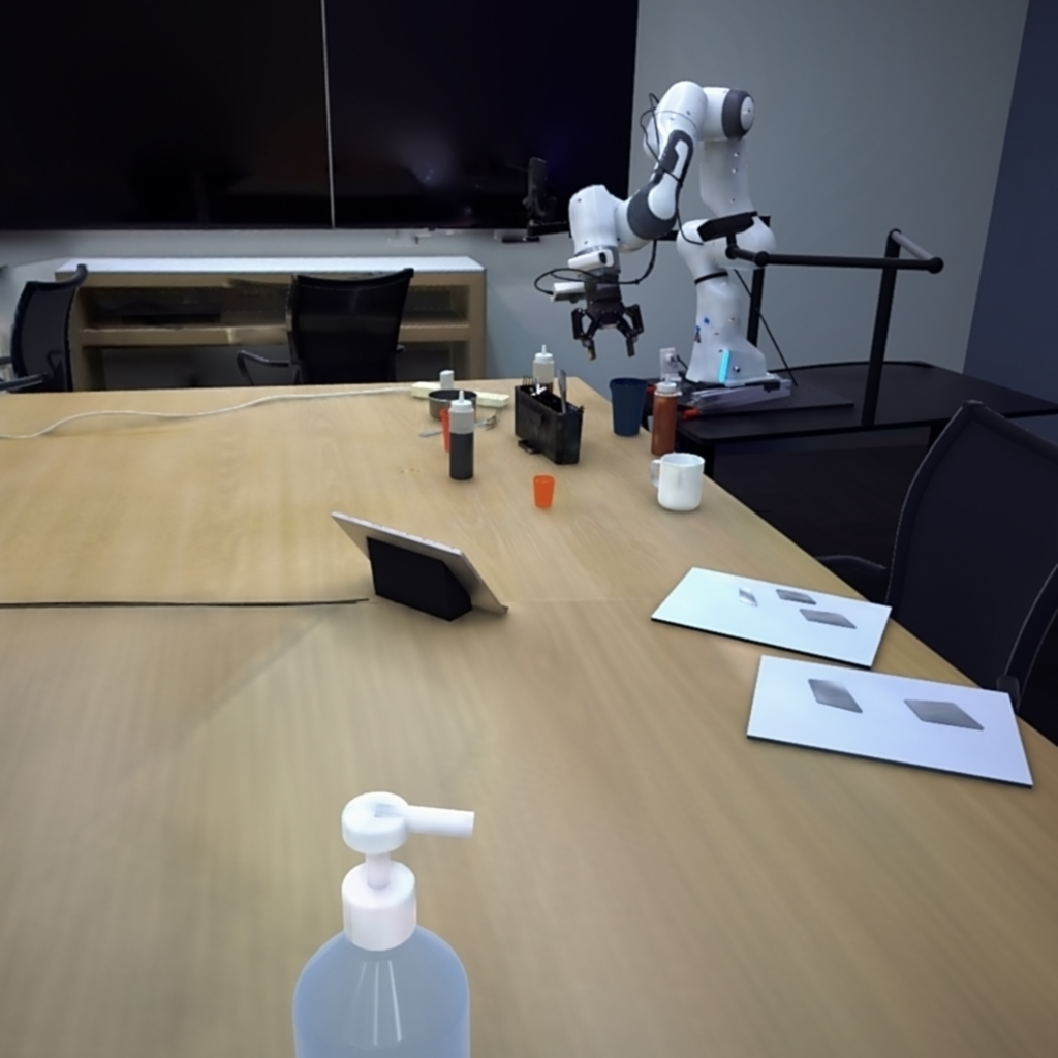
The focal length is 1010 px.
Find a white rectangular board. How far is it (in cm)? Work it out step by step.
Location: (897, 717)
Edge pixels: (754, 694), (1021, 741)
Size in the image = √((1021 - 754)² + (741 - 694)²) = 271 px
True size ≈ 30.1 cm
Distance from the camera = focal length · true size / size in the image = 1010 · 30.1 / 271 = 112.2 cm
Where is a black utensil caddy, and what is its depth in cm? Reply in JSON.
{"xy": [562, 444], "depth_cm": 209.1}
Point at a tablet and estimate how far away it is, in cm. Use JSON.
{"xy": [409, 579], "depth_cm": 143.2}
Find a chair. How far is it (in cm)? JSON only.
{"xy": [352, 350], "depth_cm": 339.0}
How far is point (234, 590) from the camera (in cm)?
149.6
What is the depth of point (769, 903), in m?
0.911
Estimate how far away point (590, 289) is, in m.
2.037
